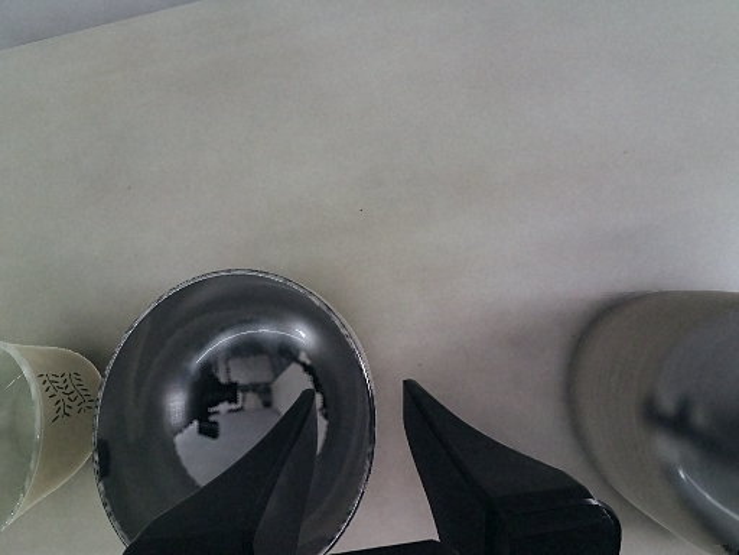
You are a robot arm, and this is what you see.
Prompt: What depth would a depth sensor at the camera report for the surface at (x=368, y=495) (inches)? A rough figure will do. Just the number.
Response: 6

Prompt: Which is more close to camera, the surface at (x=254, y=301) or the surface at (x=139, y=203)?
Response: surface at (x=254, y=301)

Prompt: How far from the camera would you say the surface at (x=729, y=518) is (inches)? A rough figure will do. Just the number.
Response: 4

